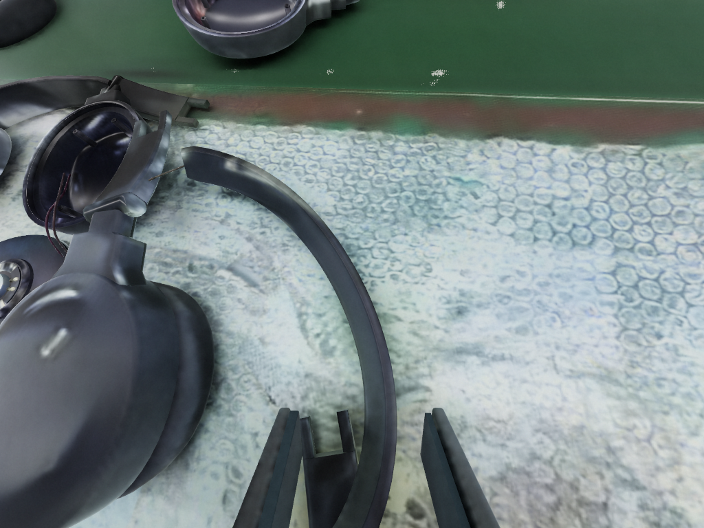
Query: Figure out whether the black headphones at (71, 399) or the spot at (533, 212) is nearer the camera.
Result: black headphones at (71, 399)
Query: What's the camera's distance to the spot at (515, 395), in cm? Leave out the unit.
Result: 11.9
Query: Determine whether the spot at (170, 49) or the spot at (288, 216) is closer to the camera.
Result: spot at (288, 216)
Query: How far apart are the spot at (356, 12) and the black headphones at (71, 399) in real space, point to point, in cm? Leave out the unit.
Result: 32.0
